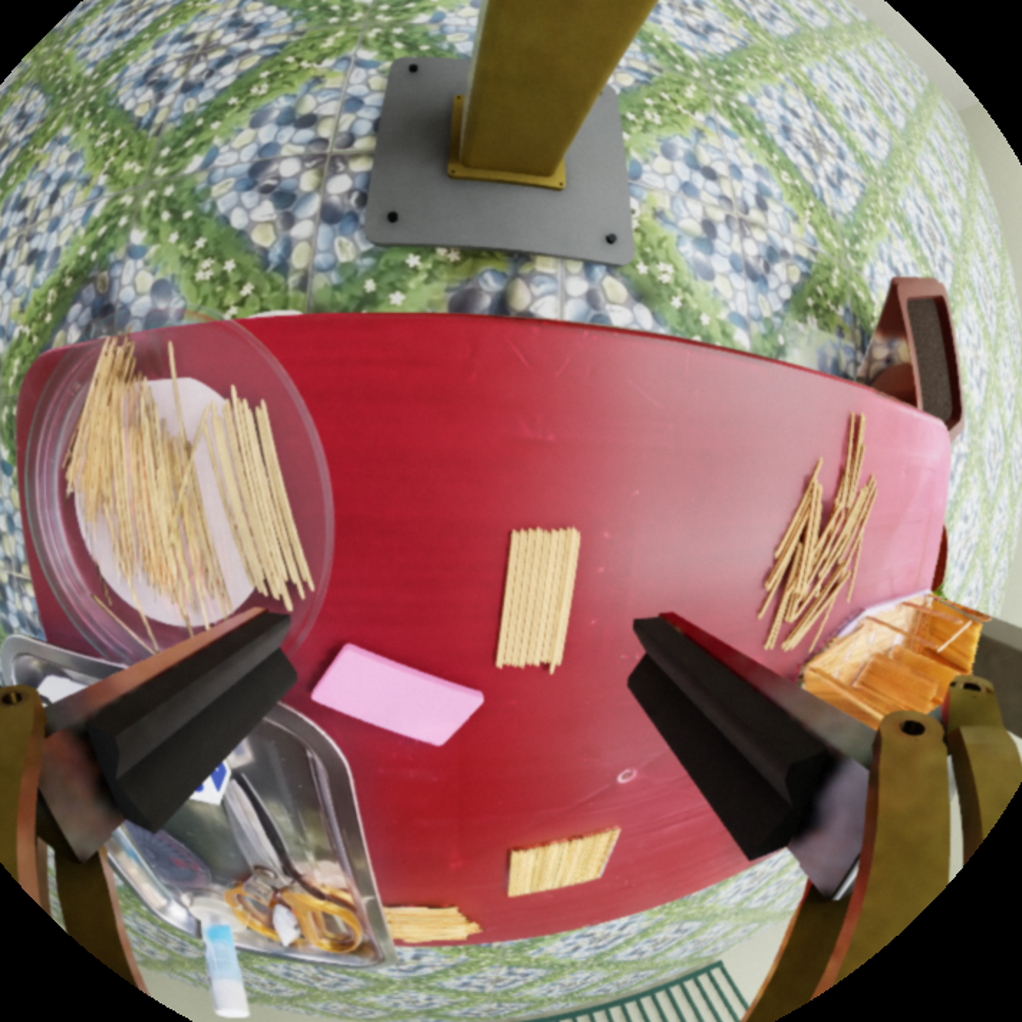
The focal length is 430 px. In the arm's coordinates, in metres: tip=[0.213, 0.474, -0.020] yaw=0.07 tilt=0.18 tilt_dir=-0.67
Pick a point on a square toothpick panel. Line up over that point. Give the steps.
Square toothpick panel: pixel (597, 850)
Going straight down, the gripper lands at: (454, 594)
Offset right in the image ≈ 0.080 m
Offset up in the image ≈ -0.187 m
Image right, in the arm's axes = (cos(yaw), sin(yaw)) = (cos(0.07), sin(0.07)) = (0.998, 0.070)
Image up, in the arm's axes = (-sin(yaw), cos(yaw)) = (-0.070, 0.998)
Move = offset right · image right + offset up · image up = 0.080 · (0.998, 0.070) + (-0.187) · (-0.070, 0.998) = (0.093, -0.181) m
Goal = tip + move = (0.213, 0.474) + (0.093, -0.181) = (0.306, 0.293) m
Distance to move = √(0.093² + (-0.181)²) = 0.203 m
Lined up before moving (within 0.02 m)? 0.203 ≥ 0.02, so no
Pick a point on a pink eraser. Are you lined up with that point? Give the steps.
Pink eraser: pixel (416, 704)
Going straight down, the gripper lands at: (454, 594)
Offset right in the image ≈ -0.016 m
Offset up in the image ≈ -0.046 m
Image right, in the arm's axes = (cos(yaw), sin(yaw)) = (cos(0.07), sin(0.07)) = (0.998, 0.070)
Image up, in the arm's axes = (-sin(yaw), cos(yaw)) = (-0.070, 0.998)
Move = offset right · image right + offset up · image up = -0.016 · (0.998, 0.070) + (-0.046) · (-0.070, 0.998) = (-0.013, -0.047) m
Goal = tip + move = (0.213, 0.474) + (-0.013, -0.047) = (0.200, 0.427) m
Distance to move = √((-0.013)² + (-0.047)²) = 0.049 m
Lined up (within 0.02 m)? 0.049 ≥ 0.02, so no
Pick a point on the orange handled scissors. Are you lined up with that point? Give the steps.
Orange handled scissors: pixel (264, 857)
Going straight down, the gripper lands at: (454, 594)
Offset right in the image ≈ -0.115 m
Offset up in the image ≈ -0.169 m
Image right, in the arm's axes = (cos(yaw), sin(yaw)) = (cos(0.07), sin(0.07)) = (0.998, 0.070)
Image up, in the arm's axes = (-sin(yaw), cos(yaw)) = (-0.070, 0.998)
Move = offset right · image right + offset up · image up = -0.115 · (0.998, 0.070) + (-0.169) · (-0.070, 0.998) = (-0.103, -0.177) m
Goal = tip + move = (0.213, 0.474) + (-0.103, -0.177) = (0.110, 0.297) m
Distance to move = √((-0.103)² + (-0.177)²) = 0.205 m
Lined up (within 0.02 m)? 0.205 ≥ 0.02, so no
